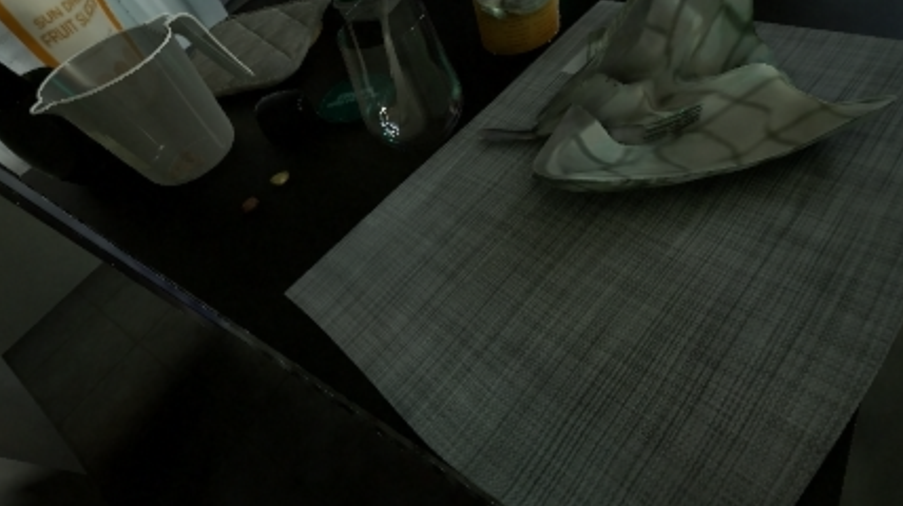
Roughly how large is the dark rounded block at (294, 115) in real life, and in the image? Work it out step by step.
Physical size ≈ 6.0 cm
Opposite edges: (257, 125), (316, 110)
Apparent size = sqrt((316 - 257)^2 + (125 - 110)^2) = 61 px
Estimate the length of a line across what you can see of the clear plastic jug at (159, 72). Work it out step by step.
Physical size ≈ 15.8 cm
Opposite edges: (115, 153), (191, 17)
Apparent size = sqrt((191 - 115)^2 + (153 - 17)^2) = 156 px
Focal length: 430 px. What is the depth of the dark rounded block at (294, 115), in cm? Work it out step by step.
Depth = focal length * physical size / apparent size = 430 * 6.0 / 61 = 42.3 cm
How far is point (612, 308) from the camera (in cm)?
26.8
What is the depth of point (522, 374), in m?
0.259
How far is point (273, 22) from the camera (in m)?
0.620
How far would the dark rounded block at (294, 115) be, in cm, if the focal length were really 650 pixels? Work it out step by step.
Depth = focal length * physical size / apparent size = 650 * 6.0 / 61 = 63.9 cm
